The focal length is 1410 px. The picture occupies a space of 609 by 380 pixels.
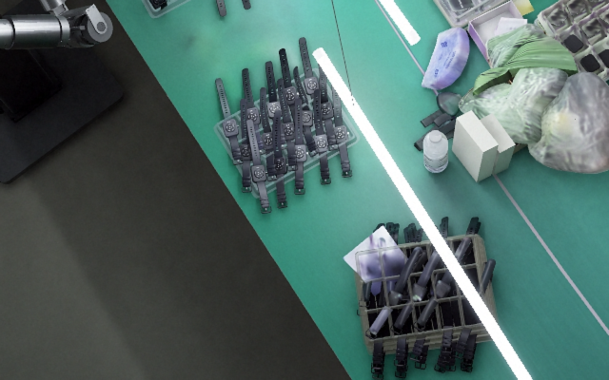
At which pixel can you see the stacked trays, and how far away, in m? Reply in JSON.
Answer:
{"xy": [408, 298], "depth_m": 3.334}

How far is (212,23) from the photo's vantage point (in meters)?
3.706

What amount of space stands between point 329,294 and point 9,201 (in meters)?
1.391

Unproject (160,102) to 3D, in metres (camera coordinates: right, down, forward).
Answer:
(-0.457, -0.279, 4.464)

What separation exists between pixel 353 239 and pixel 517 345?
47.6 centimetres

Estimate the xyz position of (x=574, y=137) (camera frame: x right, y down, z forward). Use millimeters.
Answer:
(653, -128, 3410)

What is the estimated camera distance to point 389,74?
3613 millimetres

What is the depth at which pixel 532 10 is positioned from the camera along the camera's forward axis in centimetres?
362.1

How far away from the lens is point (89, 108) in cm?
443.7

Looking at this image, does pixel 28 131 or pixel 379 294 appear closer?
pixel 379 294

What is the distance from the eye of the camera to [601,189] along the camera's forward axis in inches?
136.49

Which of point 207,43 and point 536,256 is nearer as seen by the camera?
point 536,256

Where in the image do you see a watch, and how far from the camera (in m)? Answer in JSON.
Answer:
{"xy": [307, 115], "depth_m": 3.585}

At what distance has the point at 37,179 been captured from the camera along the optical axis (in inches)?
174.50

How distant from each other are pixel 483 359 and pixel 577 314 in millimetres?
249

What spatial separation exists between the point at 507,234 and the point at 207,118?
2.695ft

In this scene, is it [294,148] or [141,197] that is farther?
[141,197]

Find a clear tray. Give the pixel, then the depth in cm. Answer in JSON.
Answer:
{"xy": [224, 139], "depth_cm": 358.7}

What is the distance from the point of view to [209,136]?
3.615m

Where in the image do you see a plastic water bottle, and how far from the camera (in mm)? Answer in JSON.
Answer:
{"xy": [438, 161], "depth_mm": 3430}

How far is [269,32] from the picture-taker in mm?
3681
